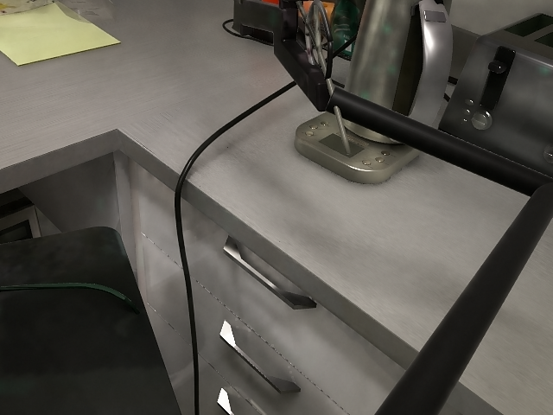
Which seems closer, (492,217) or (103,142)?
(492,217)

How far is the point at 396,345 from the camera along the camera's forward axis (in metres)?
0.616

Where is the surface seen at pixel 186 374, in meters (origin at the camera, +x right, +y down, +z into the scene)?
(-0.187, 0.346, 1.166)

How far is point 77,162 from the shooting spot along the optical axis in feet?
2.840

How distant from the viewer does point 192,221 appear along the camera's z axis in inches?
35.04

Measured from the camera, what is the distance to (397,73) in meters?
0.808

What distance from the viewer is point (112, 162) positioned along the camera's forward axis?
0.952 metres

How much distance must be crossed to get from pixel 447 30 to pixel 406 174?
8.76 inches

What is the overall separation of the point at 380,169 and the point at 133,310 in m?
0.416

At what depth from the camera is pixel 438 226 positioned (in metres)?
0.766

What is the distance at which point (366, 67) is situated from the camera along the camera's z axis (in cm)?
82.7

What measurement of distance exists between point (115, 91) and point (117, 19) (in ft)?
1.127

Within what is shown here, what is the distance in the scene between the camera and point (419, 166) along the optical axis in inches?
34.68

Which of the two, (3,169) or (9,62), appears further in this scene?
(9,62)

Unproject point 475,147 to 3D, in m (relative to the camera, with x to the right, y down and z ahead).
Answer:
(0.166, -0.050, 0.471)

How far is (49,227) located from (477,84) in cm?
96.8

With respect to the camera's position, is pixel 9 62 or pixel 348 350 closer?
pixel 348 350
